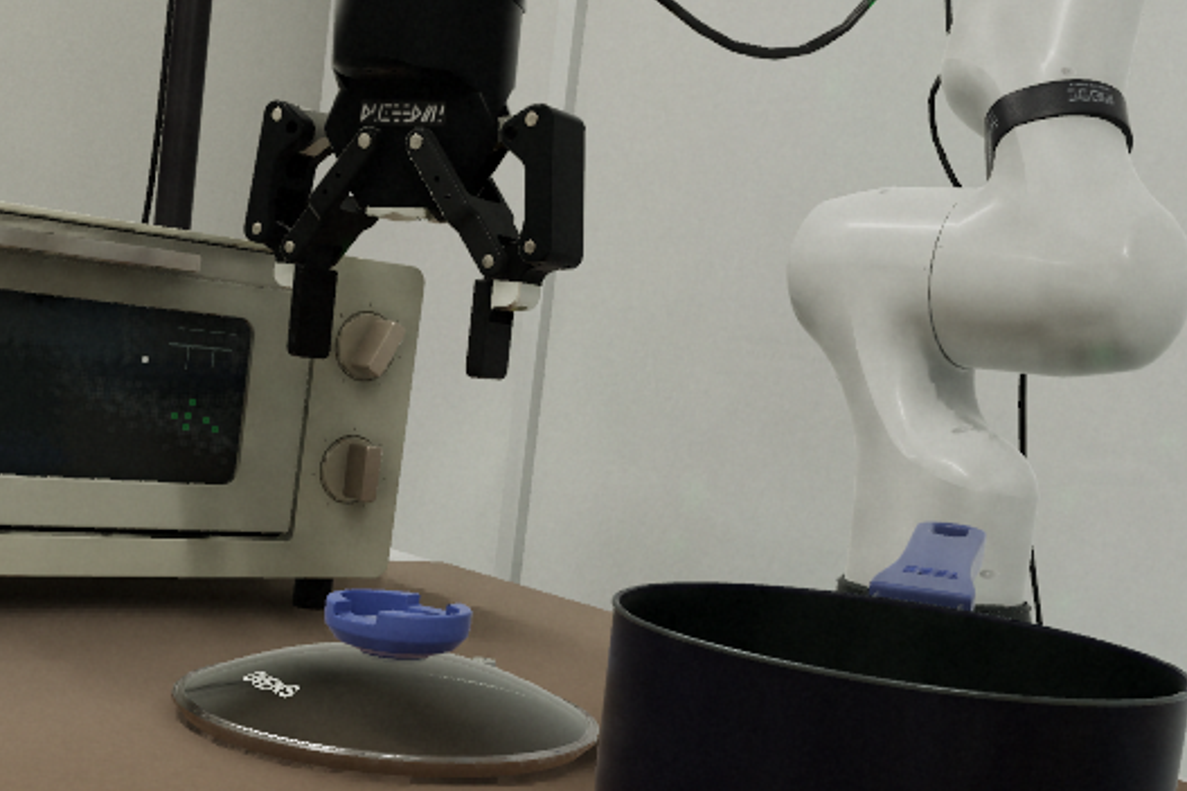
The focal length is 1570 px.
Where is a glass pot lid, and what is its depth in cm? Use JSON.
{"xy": [485, 710], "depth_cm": 59.4}
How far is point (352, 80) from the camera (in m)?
0.63
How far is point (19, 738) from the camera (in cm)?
55.1
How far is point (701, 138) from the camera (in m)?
1.90
